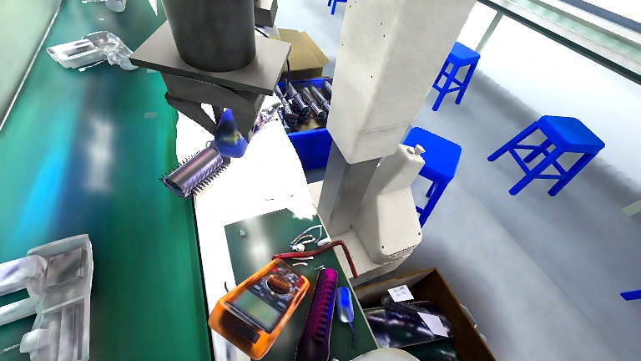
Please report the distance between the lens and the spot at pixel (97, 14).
~114.0 cm.
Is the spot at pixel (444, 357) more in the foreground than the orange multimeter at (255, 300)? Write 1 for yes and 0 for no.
0
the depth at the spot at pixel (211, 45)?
~16.6 cm.
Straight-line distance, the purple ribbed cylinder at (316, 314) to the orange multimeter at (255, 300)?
~12.9 cm.
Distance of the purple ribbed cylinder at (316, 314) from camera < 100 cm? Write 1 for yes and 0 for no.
1
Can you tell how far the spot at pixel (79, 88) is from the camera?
~81.5 cm.
